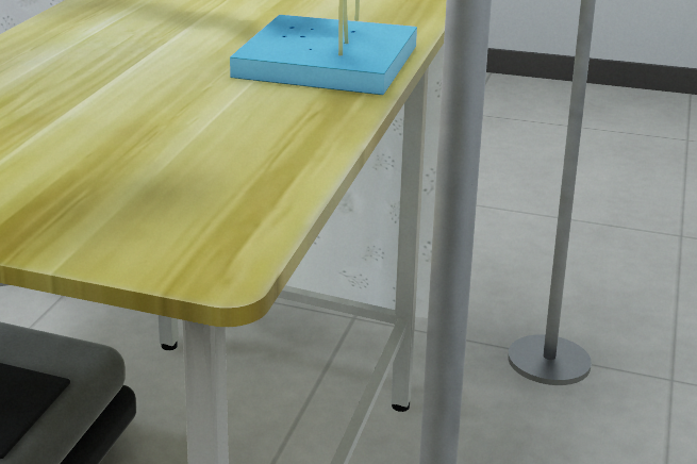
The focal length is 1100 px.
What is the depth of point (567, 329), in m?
2.183
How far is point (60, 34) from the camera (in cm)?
157.6
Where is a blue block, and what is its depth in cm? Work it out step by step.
Location: (280, 47)
Edges: (241, 46), (406, 61)
Apparent span = sqrt((406 - 241)**2 + (61 - 46)**2) = 166 px
True span ~ 21.0 cm
Distance = focal length * true span / apparent span = 1100 * 21.0 / 166 = 139.2 cm
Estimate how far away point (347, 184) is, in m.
1.118
